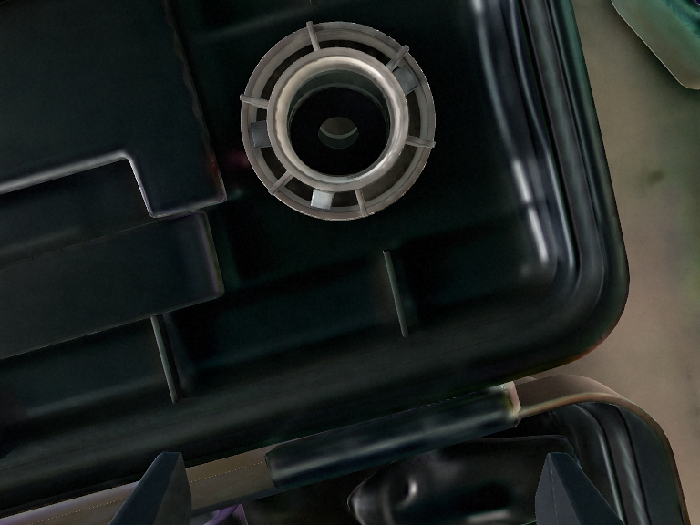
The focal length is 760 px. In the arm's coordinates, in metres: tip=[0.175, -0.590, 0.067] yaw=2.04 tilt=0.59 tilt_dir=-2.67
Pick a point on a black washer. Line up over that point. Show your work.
Black washer: pixel (346, 100)
Where the gripper would land: (358, 349)
Gap right in the image ≈ -0.004 m
Gap up in the image ≈ 0.066 m
Image right, in the arm's axes = (cos(yaw), sin(yaw)) = (cos(2.04), sin(2.04)) = (-0.452, 0.892)
Image up, in the arm's axes = (-sin(yaw), cos(yaw)) = (-0.892, -0.452)
Move = gap right · image right + gap up · image up = -0.004 · (-0.452, 0.892) + 0.066 · (-0.892, -0.452) = (-0.057, -0.033) m
Goal = tip + move = (0.175, -0.590) + (-0.057, -0.033) = (0.118, -0.623) m
Distance to move = √((-0.057)² + (-0.033)²) = 0.066 m
Lined up before the move (within 0.02 m)? 0.066 ≥ 0.02, so no
